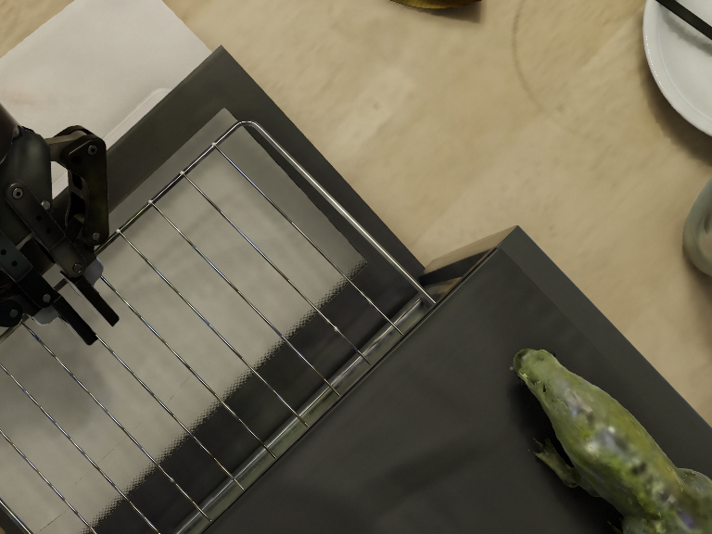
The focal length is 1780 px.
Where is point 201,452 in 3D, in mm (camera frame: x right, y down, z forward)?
(-87, 105, 1007)

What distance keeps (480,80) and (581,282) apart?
0.455 feet

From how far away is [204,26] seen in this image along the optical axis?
1.082 m

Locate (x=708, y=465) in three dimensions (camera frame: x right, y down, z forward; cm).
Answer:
(17.0, 9.6, 85.6)

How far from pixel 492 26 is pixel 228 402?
289 millimetres

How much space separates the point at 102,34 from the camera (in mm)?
1073

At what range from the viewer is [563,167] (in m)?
1.089

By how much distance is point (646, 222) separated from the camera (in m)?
1.088

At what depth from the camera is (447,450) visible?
0.845 meters

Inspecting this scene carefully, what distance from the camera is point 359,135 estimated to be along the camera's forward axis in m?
1.080

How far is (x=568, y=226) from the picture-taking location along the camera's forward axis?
1.083 meters

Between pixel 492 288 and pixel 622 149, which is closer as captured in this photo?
pixel 492 288

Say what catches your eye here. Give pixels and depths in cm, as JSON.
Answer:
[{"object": "toaster oven rack", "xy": [273, 141], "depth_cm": 99.6}, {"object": "green toy animal", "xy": [635, 464], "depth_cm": 79.7}]

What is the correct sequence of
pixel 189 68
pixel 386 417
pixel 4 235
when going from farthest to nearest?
pixel 189 68, pixel 4 235, pixel 386 417

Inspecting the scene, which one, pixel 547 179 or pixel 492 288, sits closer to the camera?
pixel 492 288

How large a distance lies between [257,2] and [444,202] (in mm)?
168

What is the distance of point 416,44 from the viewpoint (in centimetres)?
109.3

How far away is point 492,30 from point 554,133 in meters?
0.075
